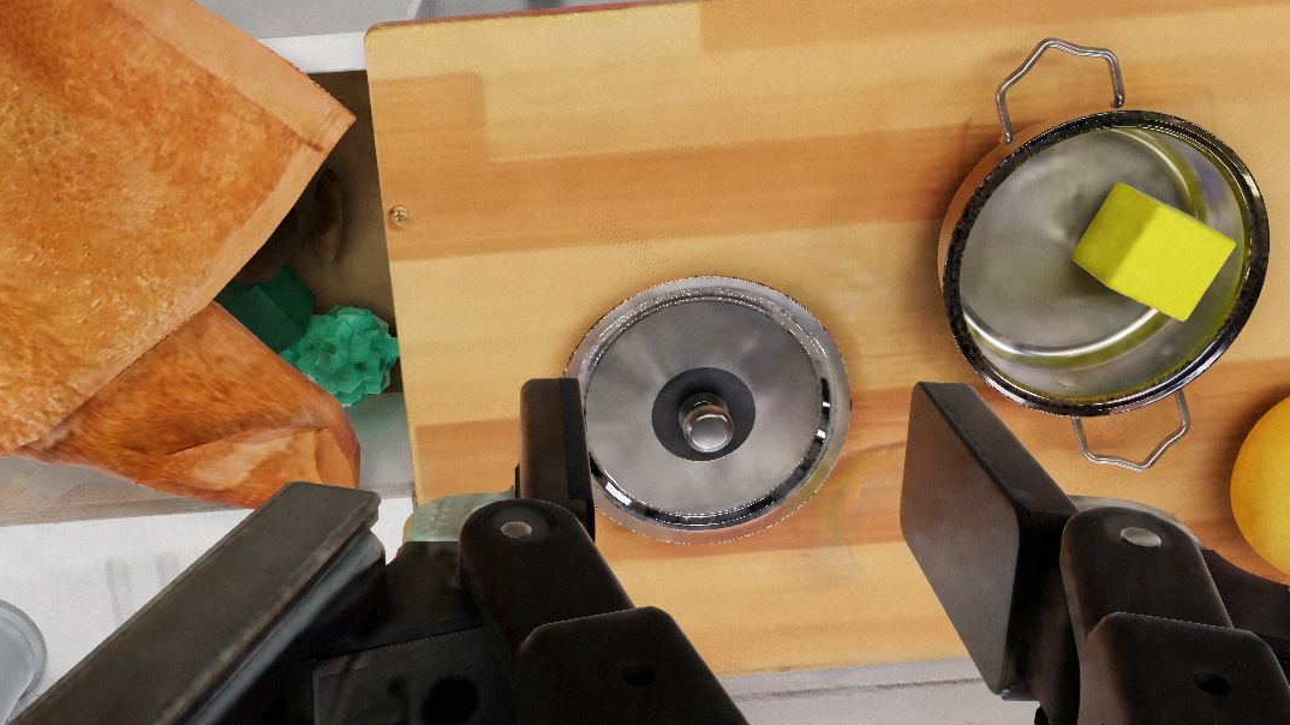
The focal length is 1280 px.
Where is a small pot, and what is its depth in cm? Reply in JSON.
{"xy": [1026, 315], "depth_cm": 43.1}
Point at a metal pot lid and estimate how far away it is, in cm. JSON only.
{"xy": [704, 363], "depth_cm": 43.0}
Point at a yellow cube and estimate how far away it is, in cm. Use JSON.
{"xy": [1151, 243], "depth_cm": 39.1}
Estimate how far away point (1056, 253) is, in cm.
42.4
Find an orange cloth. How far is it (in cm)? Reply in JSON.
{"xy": [71, 251], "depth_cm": 39.4}
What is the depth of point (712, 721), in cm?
8.5
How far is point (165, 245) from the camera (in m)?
0.409
